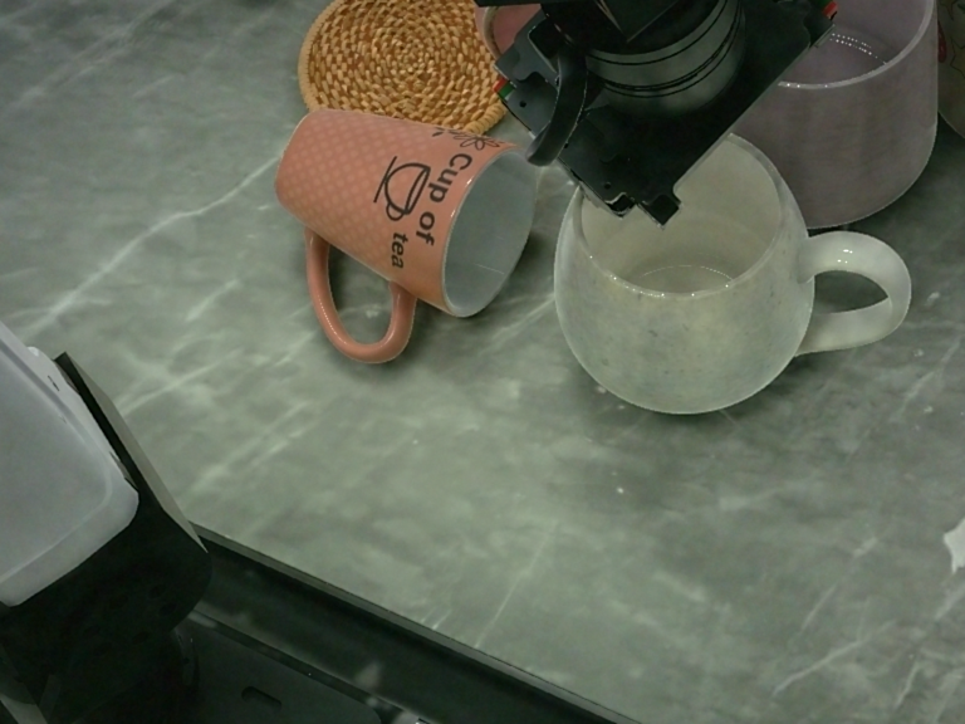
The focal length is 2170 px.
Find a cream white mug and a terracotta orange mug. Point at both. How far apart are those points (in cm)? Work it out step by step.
Cream white mug: at (637, 328), depth ≈ 76.9 cm
Terracotta orange mug: at (398, 180), depth ≈ 82.6 cm
Gap in the image plane ≈ 10.4 cm
Depth gap = 82.6 − 76.9 = 5.7 cm
Distance = √(gap in the image plane² + depth gap²) = √(10.4² + 5.7²) = 11.9 cm
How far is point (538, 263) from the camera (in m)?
0.874
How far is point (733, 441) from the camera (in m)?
0.825
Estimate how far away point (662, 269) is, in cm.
85.6
